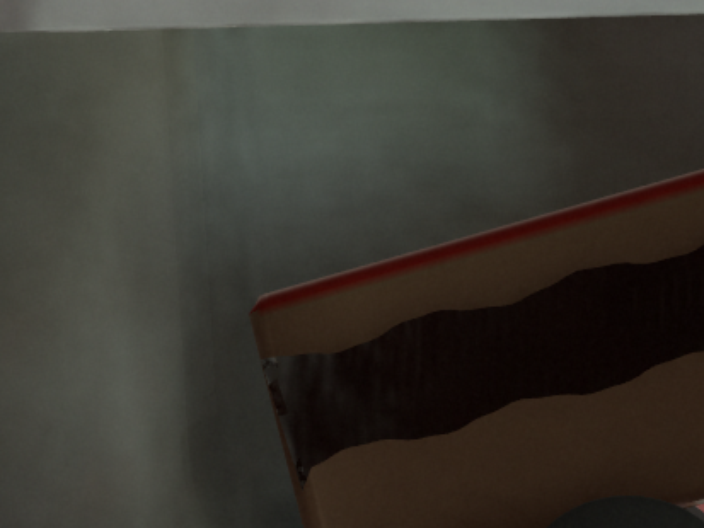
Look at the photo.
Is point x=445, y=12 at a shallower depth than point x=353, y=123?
yes
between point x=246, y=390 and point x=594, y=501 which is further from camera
point x=246, y=390
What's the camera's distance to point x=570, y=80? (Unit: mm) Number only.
281
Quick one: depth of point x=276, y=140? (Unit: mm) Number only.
289
